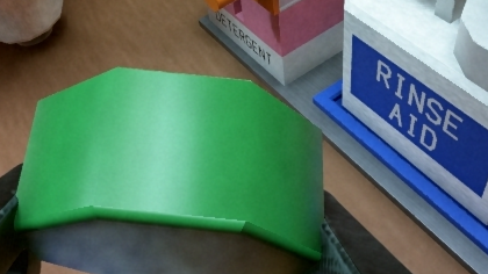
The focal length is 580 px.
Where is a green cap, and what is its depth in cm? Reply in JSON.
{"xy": [214, 210], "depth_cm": 7.2}
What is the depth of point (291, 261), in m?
0.082
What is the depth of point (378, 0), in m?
0.270
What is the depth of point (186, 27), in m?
0.415
